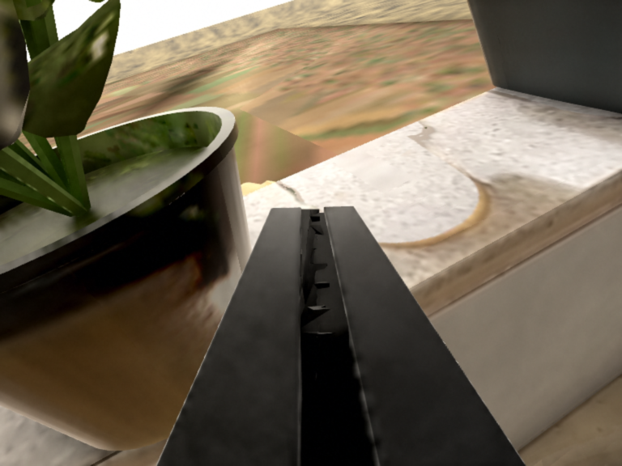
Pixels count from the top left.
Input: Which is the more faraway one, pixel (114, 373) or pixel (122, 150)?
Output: pixel (122, 150)
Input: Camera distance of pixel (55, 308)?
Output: roughly 0.068 m
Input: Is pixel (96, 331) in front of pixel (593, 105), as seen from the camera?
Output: yes
